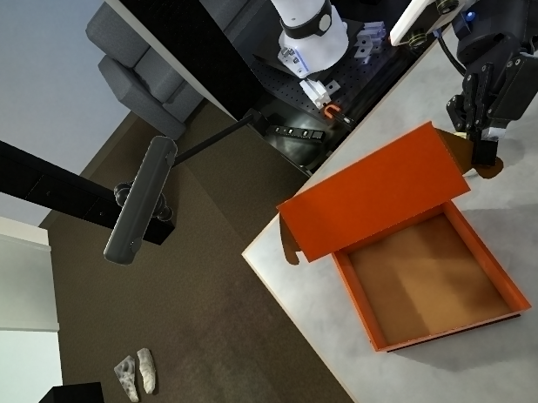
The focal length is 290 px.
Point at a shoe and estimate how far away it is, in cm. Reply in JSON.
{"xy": [148, 383], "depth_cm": 166.8}
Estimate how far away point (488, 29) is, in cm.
30.5
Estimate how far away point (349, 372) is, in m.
0.549
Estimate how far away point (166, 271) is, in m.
2.021
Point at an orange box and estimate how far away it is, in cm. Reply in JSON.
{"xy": [411, 285], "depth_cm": 54.0}
